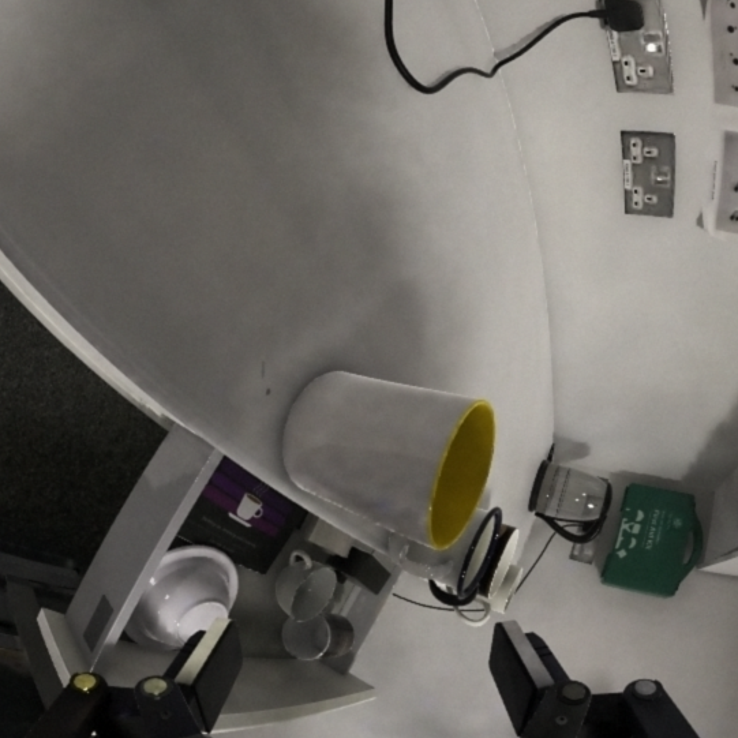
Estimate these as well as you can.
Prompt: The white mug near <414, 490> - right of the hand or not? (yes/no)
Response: yes

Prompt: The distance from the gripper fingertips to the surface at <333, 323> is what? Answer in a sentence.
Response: The straight-line distance between the gripper tips and the surface at <333, 323> is 16.9 cm.

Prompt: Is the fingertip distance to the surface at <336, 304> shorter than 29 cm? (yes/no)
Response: yes

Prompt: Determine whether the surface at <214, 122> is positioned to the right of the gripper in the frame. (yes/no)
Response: no

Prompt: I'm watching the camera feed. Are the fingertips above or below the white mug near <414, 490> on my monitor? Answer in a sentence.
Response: The fingertips appear below the white mug near <414, 490> in the image.

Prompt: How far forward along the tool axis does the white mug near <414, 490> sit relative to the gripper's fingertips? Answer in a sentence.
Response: The fingertips would draw even with the white mug near <414, 490> after a forward move of 4.4 cm.

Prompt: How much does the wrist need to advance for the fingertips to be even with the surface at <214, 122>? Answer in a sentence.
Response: Only counting the approach direction, the surface at <214, 122> is forward of the fingertip plane by 1.9 cm.

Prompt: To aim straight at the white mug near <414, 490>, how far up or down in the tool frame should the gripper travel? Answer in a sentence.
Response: The up/down move of the end effector in its own frame that lines it up with the white mug near <414, 490> is 4.1 cm up.

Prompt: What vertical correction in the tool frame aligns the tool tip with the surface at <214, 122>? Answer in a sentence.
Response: The vertical component of the surface at <214, 122>'s offset from the gripper axis, in the wrist image, is 20.6 cm up.

